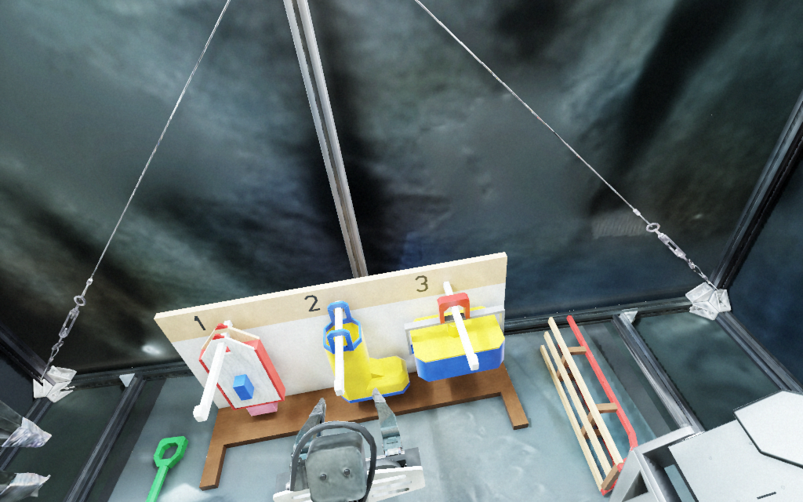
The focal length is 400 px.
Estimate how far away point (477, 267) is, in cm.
53.6
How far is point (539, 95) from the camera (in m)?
0.479
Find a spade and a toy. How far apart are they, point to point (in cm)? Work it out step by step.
Spade: pixel (181, 450), depth ≈ 59.6 cm
Toy: pixel (459, 365), depth ≈ 52.9 cm
Offset in the image plane ≈ 43.3 cm
Depth offset = 59.6 - 52.9 = 6.7 cm
Straight-line distance = √(offset in the image plane² + depth offset²) = √(43.3² + 6.7²) = 43.8 cm
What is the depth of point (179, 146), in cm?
48.6
